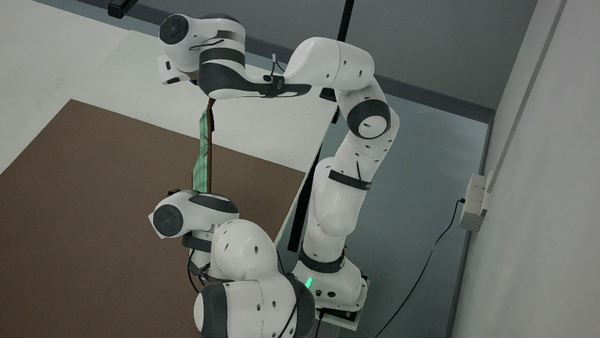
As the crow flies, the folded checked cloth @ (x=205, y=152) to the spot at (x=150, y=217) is 0.30 m.
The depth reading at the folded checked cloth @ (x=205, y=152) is 2.33 m.
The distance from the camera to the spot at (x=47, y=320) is 2.25 m.
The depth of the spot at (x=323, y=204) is 2.34 m.
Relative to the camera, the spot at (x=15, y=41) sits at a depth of 3.14 m.
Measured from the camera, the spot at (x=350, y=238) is 3.77 m away.
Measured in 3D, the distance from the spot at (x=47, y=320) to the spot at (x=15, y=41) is 1.25 m.
